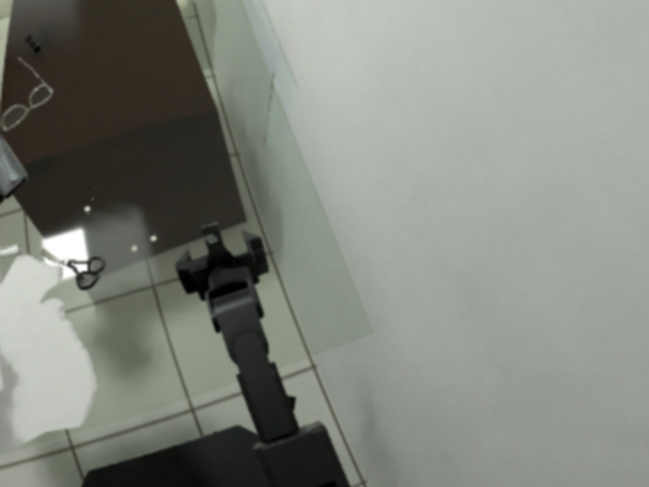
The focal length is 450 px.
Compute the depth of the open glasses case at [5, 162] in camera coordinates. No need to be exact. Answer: 80 cm
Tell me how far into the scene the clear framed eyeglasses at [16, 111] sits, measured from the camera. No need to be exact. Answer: 83 cm
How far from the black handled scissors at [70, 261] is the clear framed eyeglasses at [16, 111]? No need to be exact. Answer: 40 cm
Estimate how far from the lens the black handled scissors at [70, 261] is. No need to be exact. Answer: 78 cm
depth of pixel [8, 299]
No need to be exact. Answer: 71 cm
